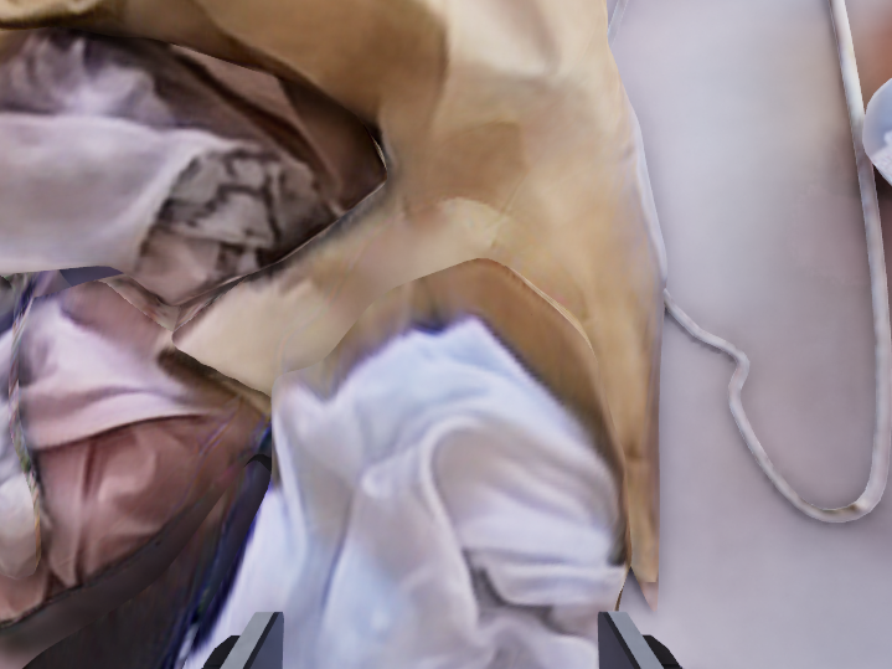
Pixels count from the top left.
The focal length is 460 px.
Lateral offset, tool tip to the point at column 201, row 526?

9.4 centimetres left

quick check: the point at column 293, row 188 left or right of the tool tip

left

By how much, and which way, is the point at column 568, row 116 off to the side of the gripper?

4.4 centimetres right

Homework: in the wrist camera image, how far above or below the gripper axis is the point at column 201, row 526?

0.7 centimetres up

Which one, up or down in the camera frame, makes the tool point straight at the point at column 568, row 116?

up

